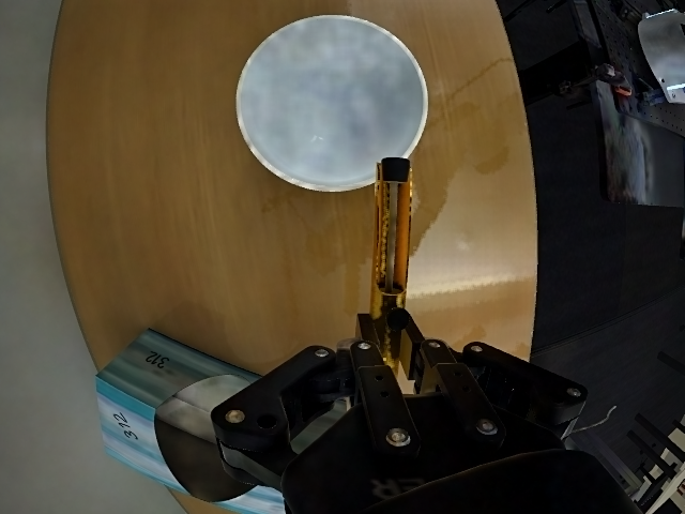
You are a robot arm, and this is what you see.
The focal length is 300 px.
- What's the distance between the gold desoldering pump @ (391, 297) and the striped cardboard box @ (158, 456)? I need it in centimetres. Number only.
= 25.3
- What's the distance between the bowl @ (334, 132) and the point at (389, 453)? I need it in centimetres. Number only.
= 23.1
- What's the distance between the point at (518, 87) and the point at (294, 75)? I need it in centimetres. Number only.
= 22.0
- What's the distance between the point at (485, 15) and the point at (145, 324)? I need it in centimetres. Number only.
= 48.8
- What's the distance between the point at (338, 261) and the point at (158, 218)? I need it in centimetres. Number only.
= 17.7
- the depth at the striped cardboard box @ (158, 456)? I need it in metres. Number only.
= 0.197
